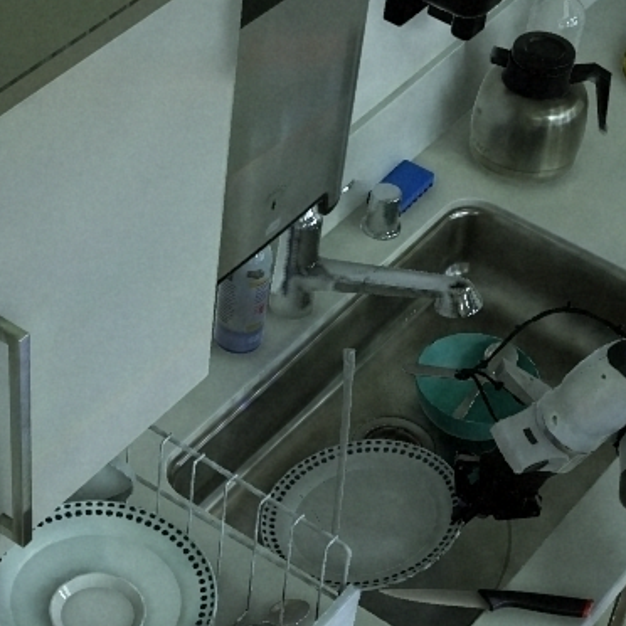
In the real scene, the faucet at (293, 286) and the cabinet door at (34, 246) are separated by 1.1 m, point to point.
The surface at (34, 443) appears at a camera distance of 1.6 m.
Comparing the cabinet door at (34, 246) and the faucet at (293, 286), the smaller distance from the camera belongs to the cabinet door.
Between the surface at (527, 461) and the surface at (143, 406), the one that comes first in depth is the surface at (143, 406).
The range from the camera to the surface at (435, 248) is 2.8 m.
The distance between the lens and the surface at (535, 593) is 2.2 m.
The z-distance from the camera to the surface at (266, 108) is 1.9 m.
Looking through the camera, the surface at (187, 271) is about 1.6 m away.
